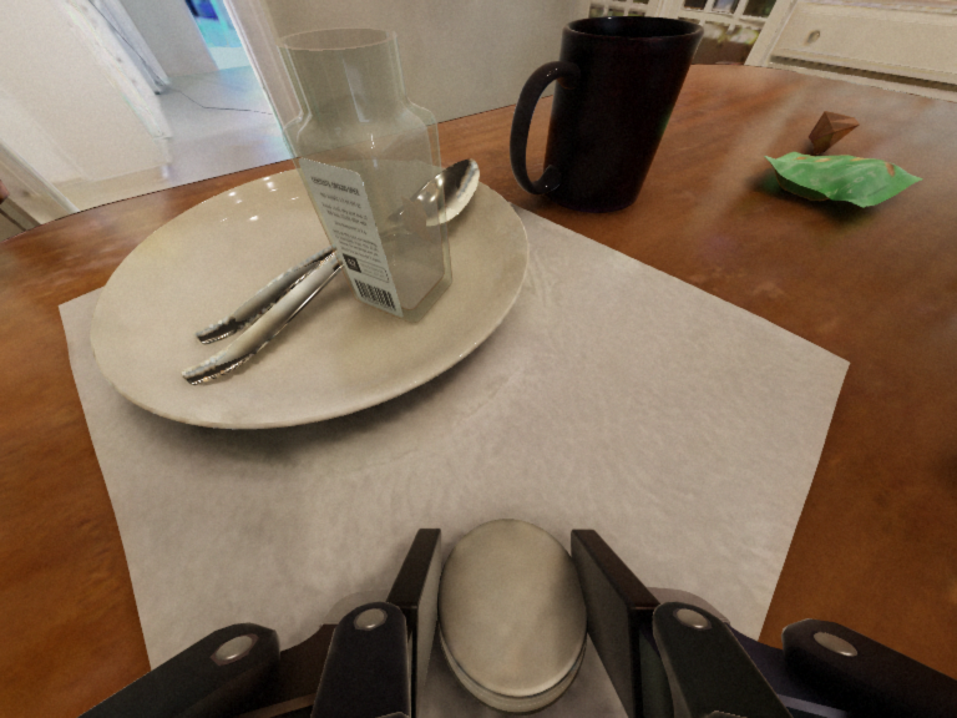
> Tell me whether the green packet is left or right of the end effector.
Right, judging by the image.
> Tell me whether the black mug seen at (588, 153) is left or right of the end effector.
Right, judging by the image.
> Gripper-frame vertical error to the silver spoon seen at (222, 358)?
The TCP, moving up or down in the tool frame to center on the silver spoon seen at (222, 358), needs to go 69 mm up.
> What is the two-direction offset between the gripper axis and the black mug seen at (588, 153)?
You'd move 66 mm to the right and 217 mm up.
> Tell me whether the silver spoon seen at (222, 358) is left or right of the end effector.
Left, judging by the image.
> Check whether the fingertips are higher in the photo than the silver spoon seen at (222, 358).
No.
